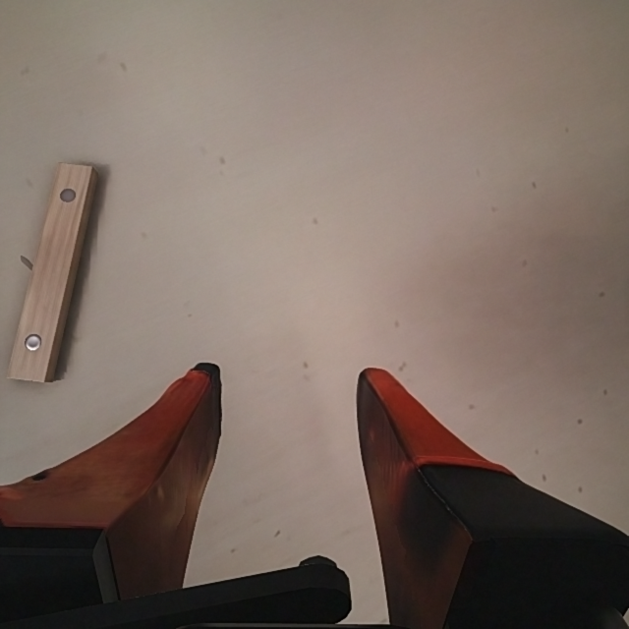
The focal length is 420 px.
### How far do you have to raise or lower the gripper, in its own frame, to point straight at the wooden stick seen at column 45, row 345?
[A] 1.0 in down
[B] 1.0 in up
[A]

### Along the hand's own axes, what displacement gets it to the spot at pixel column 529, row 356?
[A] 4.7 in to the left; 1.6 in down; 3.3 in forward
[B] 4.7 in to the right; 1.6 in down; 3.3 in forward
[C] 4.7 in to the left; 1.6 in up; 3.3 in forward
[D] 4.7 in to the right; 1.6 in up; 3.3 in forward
[B]

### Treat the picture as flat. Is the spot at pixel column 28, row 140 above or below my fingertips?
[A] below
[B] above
[B]

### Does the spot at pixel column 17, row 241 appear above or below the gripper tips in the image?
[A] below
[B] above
[B]

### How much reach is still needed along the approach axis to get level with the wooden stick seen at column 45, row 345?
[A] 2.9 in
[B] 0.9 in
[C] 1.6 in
[A]

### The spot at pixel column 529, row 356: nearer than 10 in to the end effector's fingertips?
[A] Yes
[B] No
[A]

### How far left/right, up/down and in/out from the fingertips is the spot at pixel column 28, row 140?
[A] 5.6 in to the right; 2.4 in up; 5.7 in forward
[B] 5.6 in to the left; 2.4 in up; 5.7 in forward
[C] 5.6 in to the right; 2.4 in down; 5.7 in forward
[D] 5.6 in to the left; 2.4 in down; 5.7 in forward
[B]

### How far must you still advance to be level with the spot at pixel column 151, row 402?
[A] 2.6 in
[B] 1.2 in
[A]

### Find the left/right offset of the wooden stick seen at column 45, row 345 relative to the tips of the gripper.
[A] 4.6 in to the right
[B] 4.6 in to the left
[B]

